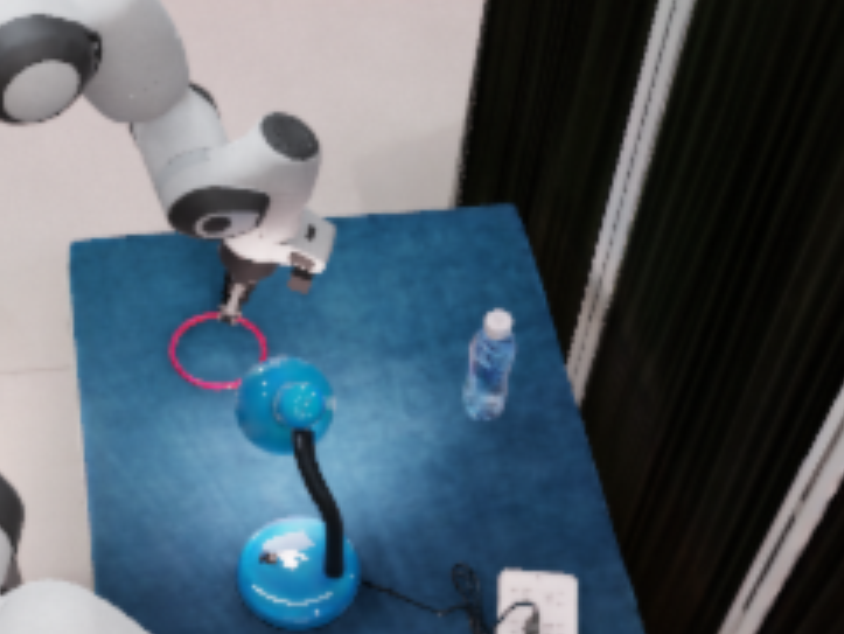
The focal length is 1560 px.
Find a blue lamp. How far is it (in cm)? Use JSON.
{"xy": [295, 394], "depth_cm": 158.7}
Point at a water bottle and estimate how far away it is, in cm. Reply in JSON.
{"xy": [495, 359], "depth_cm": 182.5}
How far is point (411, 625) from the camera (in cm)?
175.6
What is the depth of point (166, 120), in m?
1.690
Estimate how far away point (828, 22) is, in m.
1.524
